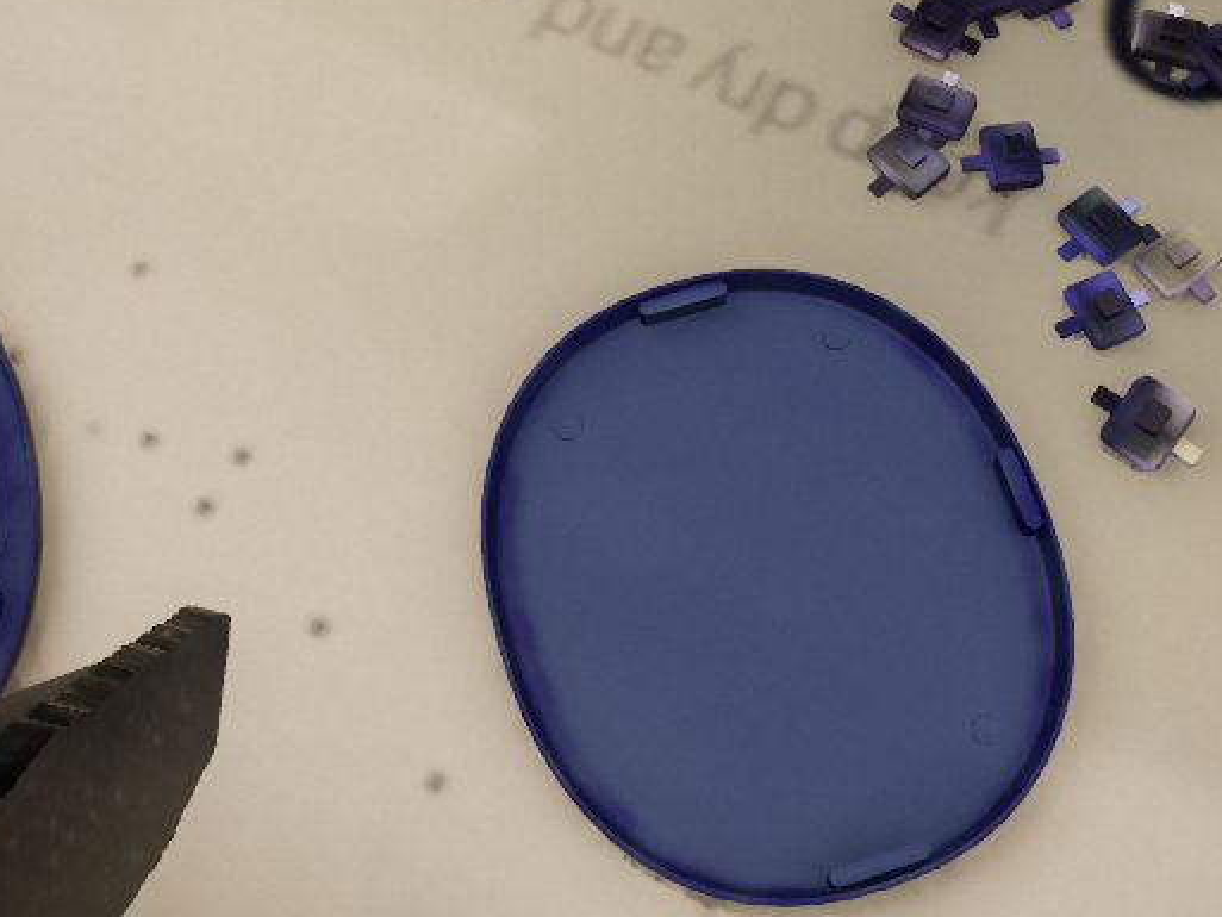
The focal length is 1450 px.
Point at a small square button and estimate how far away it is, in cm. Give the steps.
Position in the image: (1151, 403)
Endpoints: (1139, 376), (1154, 471)
Apparent size = √((1154 - 1139)² + (471 - 376)²) = 96 px
Actual size ≈ 1.3 cm
Depth = focal length × actual size / apparent size = 1450 × 1.3 / 96 = 19.6 cm
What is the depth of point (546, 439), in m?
0.19
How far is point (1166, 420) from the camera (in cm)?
18.9
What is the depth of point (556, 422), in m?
0.19
